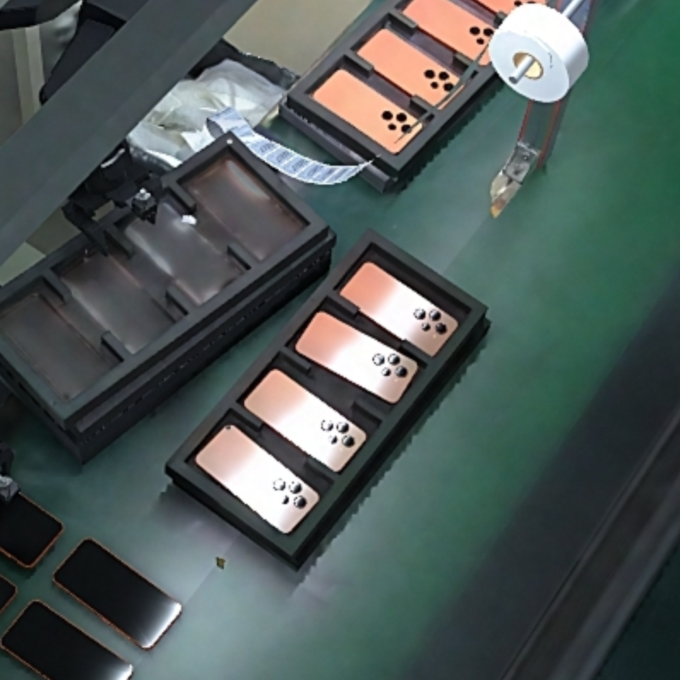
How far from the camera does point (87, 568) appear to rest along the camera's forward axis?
92.69 inches

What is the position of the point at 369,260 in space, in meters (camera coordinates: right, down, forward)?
(0.045, -0.118, 2.573)

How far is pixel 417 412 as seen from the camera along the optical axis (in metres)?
2.481

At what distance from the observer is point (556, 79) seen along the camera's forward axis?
6.470ft

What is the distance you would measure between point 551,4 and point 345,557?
101.0 cm

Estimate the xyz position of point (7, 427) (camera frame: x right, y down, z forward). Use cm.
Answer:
(-46.8, 12.4, 245.1)

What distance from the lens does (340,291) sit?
2.534 meters

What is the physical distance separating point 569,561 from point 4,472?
2.604 ft

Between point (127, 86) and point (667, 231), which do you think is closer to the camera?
point (127, 86)

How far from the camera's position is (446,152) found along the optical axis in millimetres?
2744

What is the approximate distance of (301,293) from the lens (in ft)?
8.524

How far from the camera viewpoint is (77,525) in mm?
2392

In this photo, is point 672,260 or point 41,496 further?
point 672,260

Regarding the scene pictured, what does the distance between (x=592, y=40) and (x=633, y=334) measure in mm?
560

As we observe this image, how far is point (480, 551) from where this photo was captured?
2427 millimetres

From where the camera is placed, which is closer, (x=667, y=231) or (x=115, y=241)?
(x=115, y=241)

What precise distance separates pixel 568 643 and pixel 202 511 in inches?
21.15

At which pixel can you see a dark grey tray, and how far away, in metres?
(60, 347), 2.393 metres
